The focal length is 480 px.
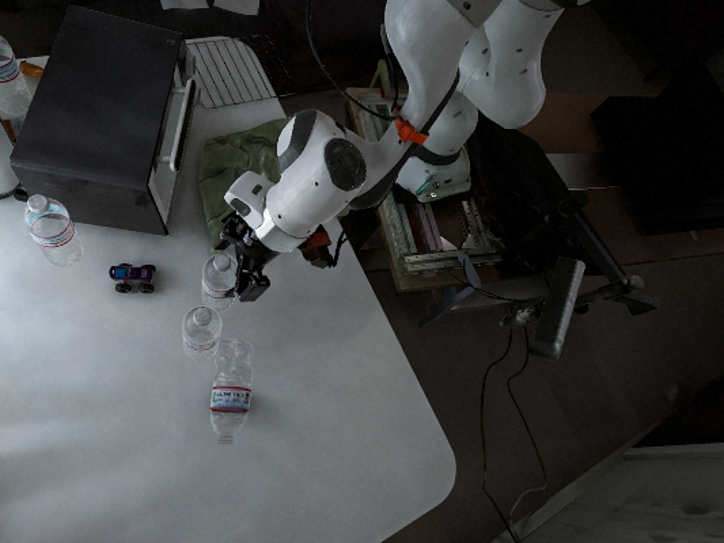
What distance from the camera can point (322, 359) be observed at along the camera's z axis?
0.969 meters

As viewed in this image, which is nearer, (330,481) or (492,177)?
(330,481)

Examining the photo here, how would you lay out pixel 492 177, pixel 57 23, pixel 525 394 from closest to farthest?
1. pixel 492 177
2. pixel 57 23
3. pixel 525 394

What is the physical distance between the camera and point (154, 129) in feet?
2.672

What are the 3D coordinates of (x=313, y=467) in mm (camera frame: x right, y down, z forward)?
(-91, 365, 886)

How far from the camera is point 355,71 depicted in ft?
7.144

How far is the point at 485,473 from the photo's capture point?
68.97 inches

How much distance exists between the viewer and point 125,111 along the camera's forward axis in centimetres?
81.0

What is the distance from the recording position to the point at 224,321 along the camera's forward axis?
0.935m

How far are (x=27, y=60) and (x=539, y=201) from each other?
3.870 ft

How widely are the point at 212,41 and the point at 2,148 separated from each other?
1.889 ft

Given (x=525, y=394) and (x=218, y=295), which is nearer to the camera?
(x=218, y=295)

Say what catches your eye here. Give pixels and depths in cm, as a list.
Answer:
- mini oven (79,150): 75.9 cm
- toy monster truck (127,273): 86.7 cm

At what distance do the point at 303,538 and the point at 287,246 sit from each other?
526 mm

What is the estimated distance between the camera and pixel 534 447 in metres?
1.867

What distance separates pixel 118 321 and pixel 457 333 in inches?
54.41

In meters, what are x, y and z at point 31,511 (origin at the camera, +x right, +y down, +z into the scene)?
(-0.516, 0.375, 0.728)

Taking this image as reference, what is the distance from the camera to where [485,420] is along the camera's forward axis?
1.853m
